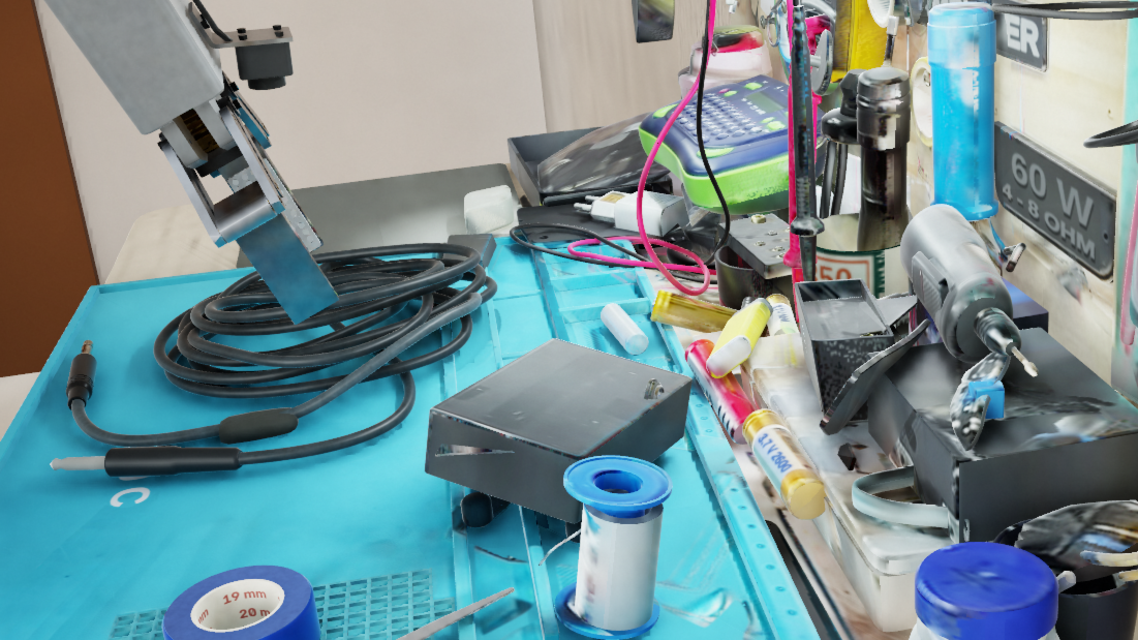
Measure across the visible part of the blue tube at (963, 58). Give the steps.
Physical size ≈ 3.0 cm
Opposite edges: (928, 58), (996, 58)
Size in the image = 996 - 928 = 68 px
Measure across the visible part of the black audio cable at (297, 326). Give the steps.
Physical size ≈ 17.8 cm
Opposite edges: (182, 389), (448, 244)
Size in the image = √((448 - 182)² + (389 - 244)²) = 303 px
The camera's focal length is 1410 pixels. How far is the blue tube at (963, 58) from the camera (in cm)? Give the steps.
Distance from the camera = focal length · physical size / size in the image = 1410 · 3.0 / 68 = 62.2 cm
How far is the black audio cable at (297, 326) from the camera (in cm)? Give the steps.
Distance from the camera = focal length · physical size / size in the image = 1410 · 17.8 / 303 = 82.8 cm
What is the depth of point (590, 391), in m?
0.61
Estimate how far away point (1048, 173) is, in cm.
60.5
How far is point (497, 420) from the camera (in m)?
0.58
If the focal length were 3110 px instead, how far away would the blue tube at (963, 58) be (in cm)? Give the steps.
Distance from the camera = focal length · physical size / size in the image = 3110 · 3.0 / 68 = 137.2 cm
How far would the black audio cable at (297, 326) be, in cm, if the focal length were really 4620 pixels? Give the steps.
Distance from the camera = focal length · physical size / size in the image = 4620 · 17.8 / 303 = 271.4 cm
